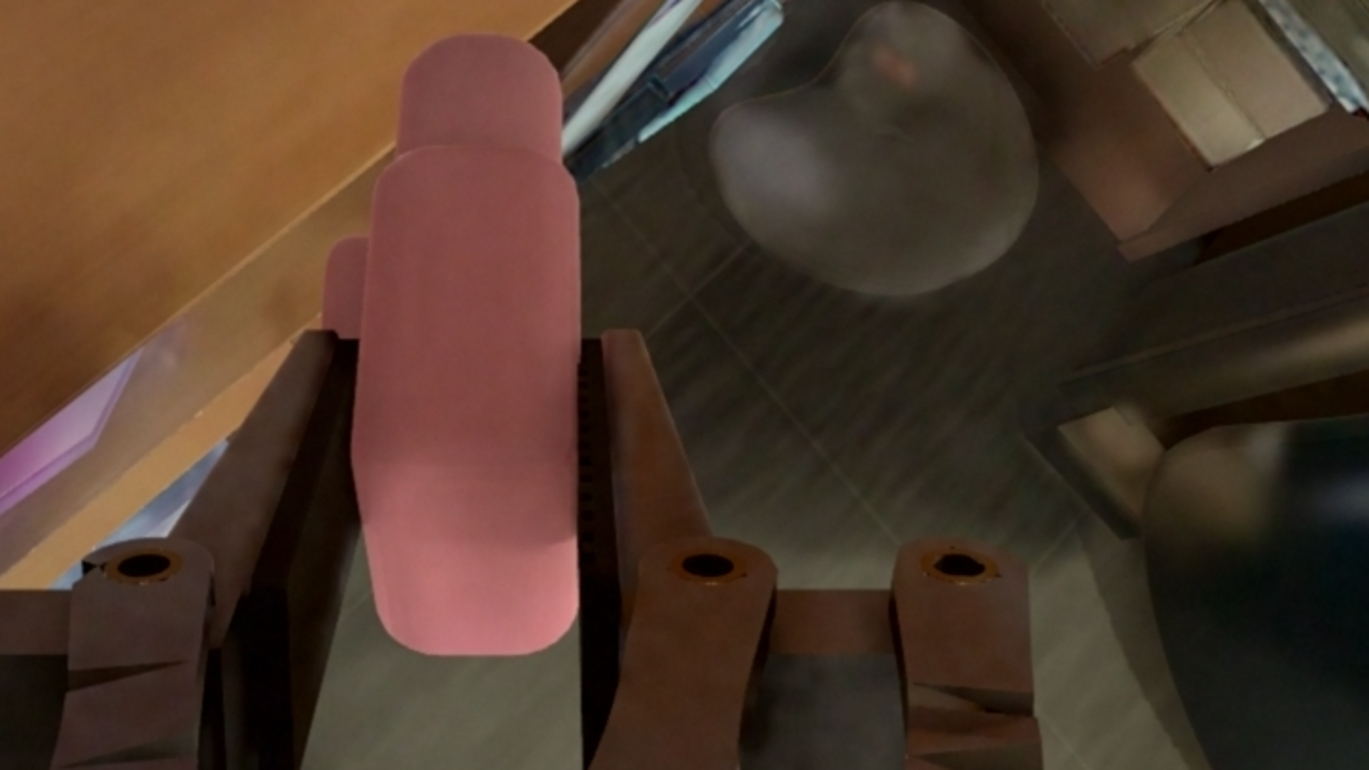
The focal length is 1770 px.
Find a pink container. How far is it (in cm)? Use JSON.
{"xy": [464, 487], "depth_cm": 18.8}
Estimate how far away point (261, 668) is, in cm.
14.9
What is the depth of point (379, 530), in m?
0.197
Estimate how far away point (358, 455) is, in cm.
19.0
